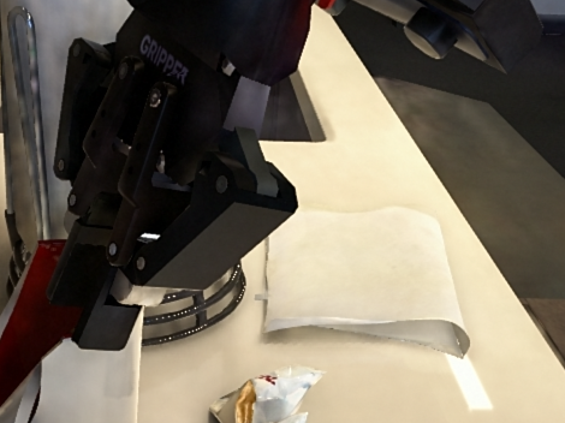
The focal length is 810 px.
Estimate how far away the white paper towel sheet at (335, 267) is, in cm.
59.2
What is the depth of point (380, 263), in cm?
61.1
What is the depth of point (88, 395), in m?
0.35
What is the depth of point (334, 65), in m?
1.14
